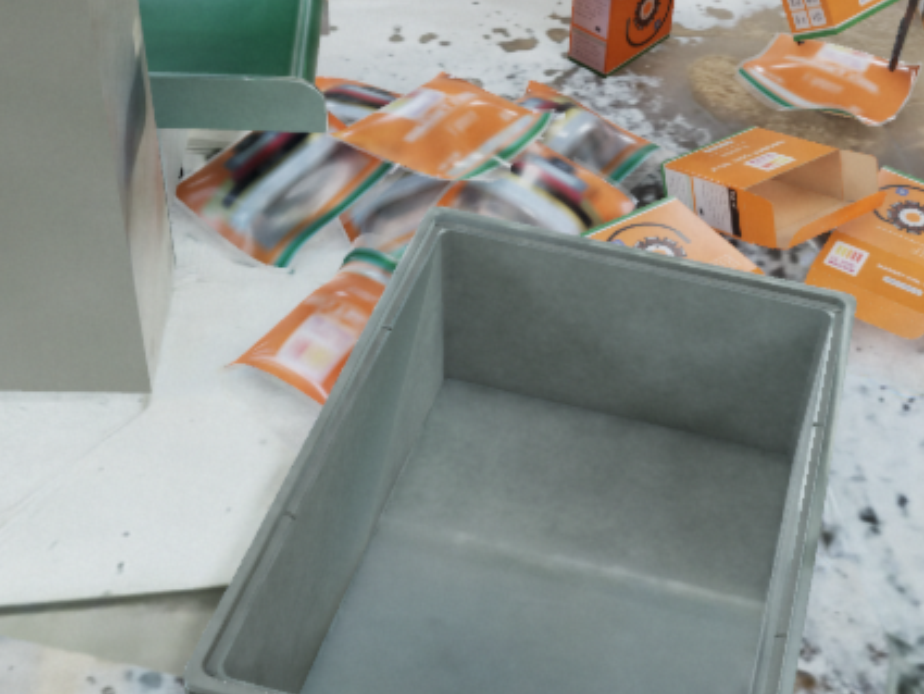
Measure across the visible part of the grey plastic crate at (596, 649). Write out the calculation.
Real span: about 29.9 cm
Opposite edges: (276, 494), (801, 639)
Apparent span = sqrt((801 - 276)^2 + (639 - 494)^2) = 545 px
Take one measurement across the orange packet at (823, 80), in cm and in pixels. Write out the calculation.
Real span: about 16.3 cm
Opposite edges: (741, 63), (908, 98)
Apparent span = sqrt((908 - 741)^2 + (98 - 63)^2) = 171 px
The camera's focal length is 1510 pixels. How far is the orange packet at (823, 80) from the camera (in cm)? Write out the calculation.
Depth = focal length * real span / apparent span = 1510 * 16.3 / 171 = 143.9 cm
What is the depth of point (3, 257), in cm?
98.1
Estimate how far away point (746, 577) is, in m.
1.00
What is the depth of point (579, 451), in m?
1.07
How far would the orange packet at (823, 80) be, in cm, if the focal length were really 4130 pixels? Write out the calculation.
Depth = focal length * real span / apparent span = 4130 * 16.3 / 171 = 393.7 cm
